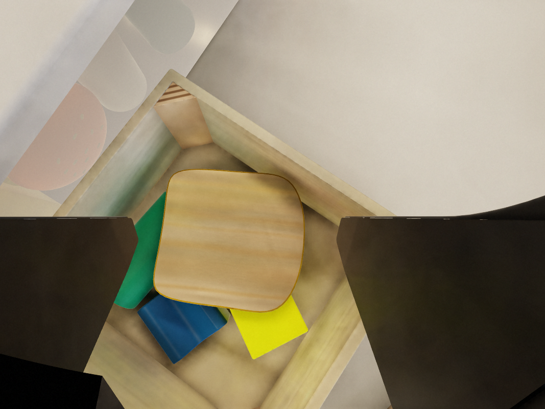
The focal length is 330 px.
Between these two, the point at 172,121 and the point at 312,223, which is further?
the point at 312,223

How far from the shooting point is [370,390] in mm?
185

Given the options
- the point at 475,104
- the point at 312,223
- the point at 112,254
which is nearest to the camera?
the point at 112,254

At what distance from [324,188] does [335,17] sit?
0.455ft

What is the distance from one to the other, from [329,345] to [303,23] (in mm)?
195

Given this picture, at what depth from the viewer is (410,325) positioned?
7.2cm

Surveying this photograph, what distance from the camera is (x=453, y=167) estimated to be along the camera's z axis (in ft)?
0.681

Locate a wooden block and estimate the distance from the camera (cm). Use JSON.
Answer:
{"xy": [249, 223], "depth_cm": 15.3}

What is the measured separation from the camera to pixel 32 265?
2.48 inches

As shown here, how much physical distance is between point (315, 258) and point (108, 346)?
118 millimetres

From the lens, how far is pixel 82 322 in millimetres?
82

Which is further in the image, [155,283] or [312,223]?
[312,223]

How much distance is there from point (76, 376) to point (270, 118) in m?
0.203

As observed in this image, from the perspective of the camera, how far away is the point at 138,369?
158 mm

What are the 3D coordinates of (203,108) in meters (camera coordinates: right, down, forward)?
(-0.032, -0.045, 0.151)

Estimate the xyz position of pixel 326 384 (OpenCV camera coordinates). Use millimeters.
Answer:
(20, 68, 126)

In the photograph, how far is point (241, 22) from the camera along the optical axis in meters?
0.217

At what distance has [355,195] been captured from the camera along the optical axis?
13.8 centimetres
